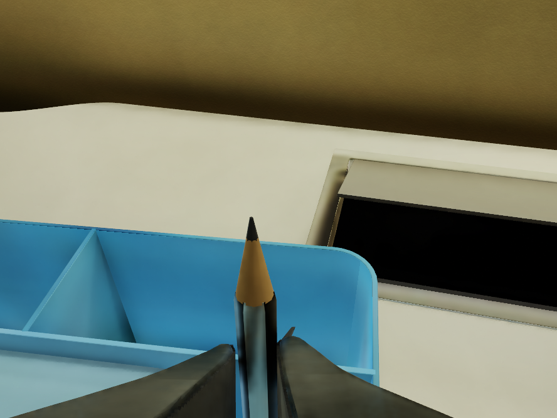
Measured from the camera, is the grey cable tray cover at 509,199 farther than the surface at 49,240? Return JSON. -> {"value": true}
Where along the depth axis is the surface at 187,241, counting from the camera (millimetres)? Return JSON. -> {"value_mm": 160}
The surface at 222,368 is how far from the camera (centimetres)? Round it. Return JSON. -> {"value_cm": 7}
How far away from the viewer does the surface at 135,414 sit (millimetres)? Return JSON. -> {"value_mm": 44}
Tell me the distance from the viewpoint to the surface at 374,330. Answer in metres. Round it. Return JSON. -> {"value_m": 0.13}
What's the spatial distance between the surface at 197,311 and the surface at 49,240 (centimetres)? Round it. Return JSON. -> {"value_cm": 6}
